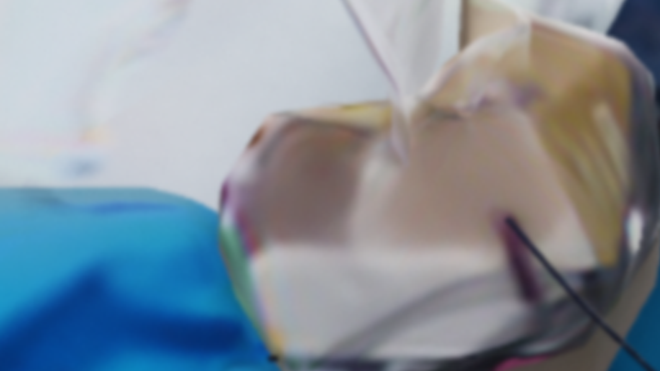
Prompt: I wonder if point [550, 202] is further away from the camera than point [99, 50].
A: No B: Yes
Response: A: No

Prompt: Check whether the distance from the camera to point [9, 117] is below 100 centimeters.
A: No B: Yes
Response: B: Yes

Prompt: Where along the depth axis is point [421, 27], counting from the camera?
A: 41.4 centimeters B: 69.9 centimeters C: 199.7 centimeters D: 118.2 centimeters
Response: B: 69.9 centimeters

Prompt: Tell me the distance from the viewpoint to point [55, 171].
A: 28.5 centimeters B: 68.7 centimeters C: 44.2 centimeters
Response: B: 68.7 centimeters

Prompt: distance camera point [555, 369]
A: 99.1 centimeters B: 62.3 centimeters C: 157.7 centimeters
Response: B: 62.3 centimeters

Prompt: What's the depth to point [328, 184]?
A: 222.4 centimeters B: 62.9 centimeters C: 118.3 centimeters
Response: B: 62.9 centimeters

